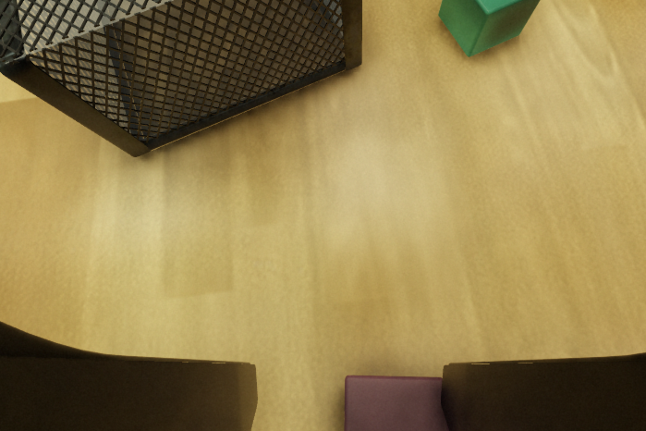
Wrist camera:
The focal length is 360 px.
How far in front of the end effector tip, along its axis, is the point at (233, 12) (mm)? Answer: 37 millimetres
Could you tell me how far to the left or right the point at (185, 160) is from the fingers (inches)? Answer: left by 2.5 inches
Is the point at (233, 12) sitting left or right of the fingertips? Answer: left
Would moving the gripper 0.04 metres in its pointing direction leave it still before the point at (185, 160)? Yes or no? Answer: yes
